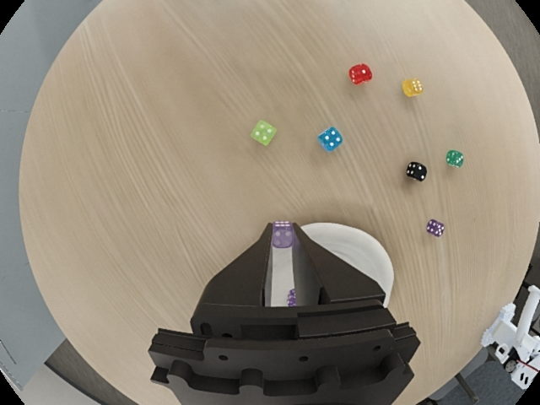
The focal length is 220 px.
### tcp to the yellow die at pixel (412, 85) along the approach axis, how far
26 mm

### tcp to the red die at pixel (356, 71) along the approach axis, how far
26 mm

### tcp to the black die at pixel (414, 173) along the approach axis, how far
25 mm

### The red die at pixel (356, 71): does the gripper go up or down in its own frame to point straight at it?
up

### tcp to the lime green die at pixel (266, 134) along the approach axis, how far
24 mm

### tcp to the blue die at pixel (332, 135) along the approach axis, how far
24 mm

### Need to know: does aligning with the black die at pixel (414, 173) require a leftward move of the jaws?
nope

